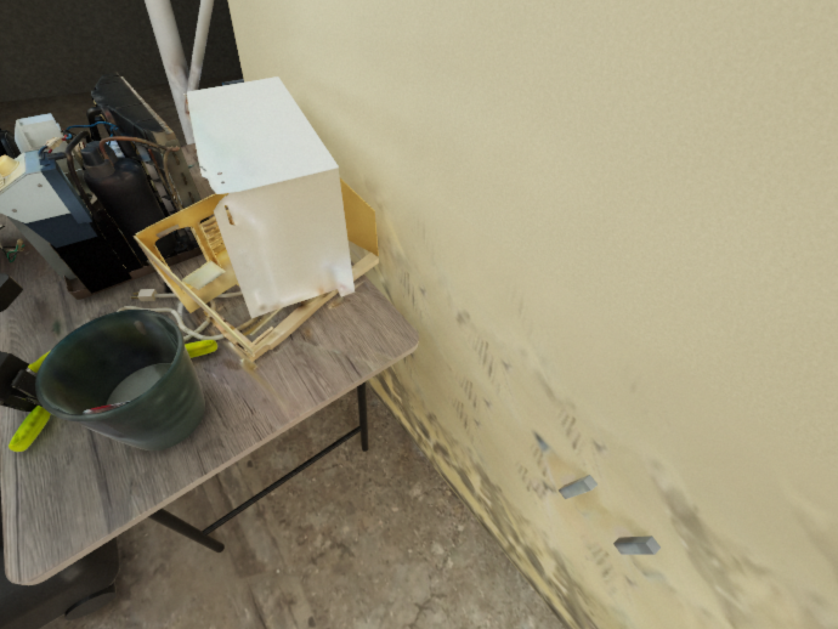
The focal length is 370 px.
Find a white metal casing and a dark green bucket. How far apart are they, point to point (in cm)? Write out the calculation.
White metal casing: at (243, 157), depth ≈ 62.6 cm
Dark green bucket: at (160, 419), depth ≈ 50.6 cm
Gap in the image plane ≈ 41.1 cm
Depth gap = 62.6 − 50.6 = 12.0 cm
Distance = √(gap in the image plane² + depth gap²) = √(41.1² + 12.0²) = 42.8 cm
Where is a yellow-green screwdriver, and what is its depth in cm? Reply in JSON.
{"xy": [18, 445], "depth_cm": 54.7}
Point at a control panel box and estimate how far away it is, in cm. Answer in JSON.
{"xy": [58, 211], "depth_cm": 62.7}
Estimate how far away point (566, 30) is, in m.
0.405
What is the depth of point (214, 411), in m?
0.616
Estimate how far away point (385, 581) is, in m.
1.050
